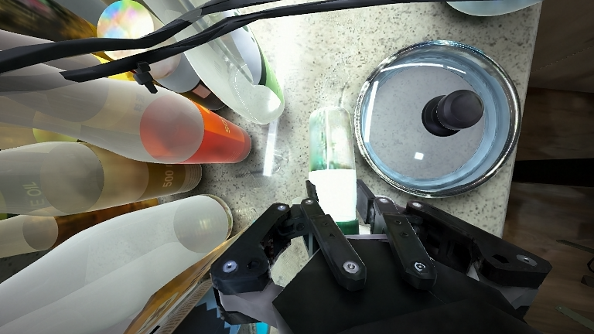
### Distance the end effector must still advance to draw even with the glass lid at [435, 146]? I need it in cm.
6.1 centimeters in the pointing direction.

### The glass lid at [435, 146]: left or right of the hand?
Easy: right.

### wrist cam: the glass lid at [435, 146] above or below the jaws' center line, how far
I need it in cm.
Approximately 2.5 centimeters up.

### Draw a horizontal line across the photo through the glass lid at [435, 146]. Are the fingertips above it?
No.

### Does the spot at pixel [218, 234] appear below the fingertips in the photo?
Yes.

